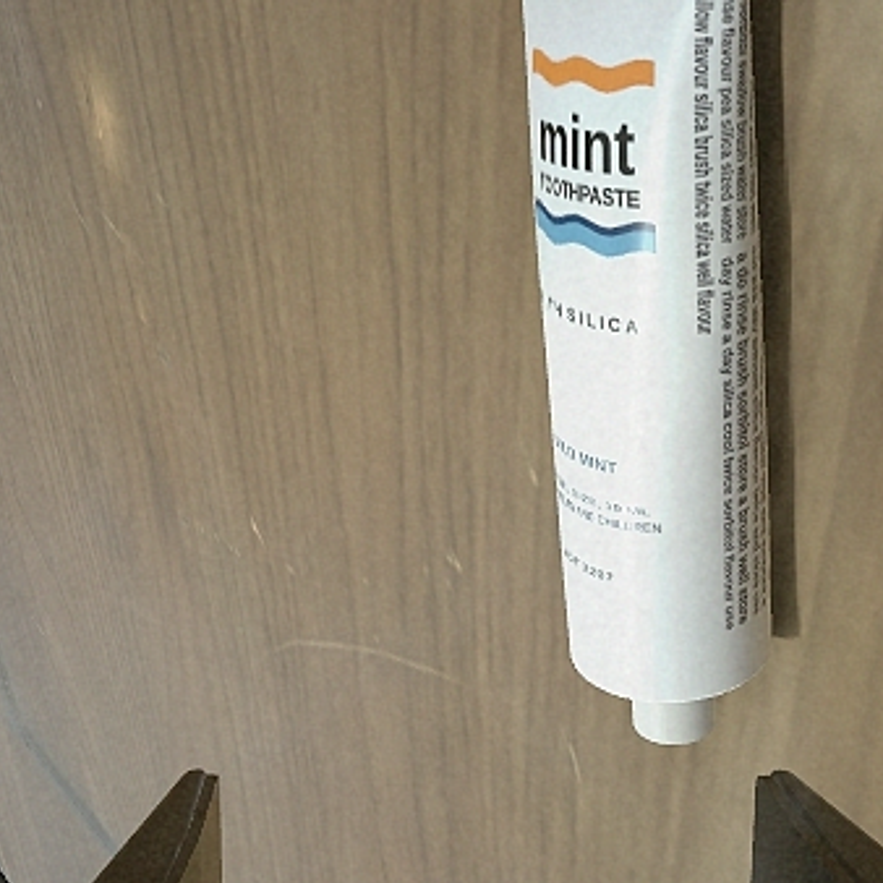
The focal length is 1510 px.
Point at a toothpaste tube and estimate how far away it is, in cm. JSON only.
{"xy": [659, 594], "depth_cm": 16.5}
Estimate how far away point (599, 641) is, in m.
0.172
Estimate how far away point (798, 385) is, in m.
0.160
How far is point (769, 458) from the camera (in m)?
0.168
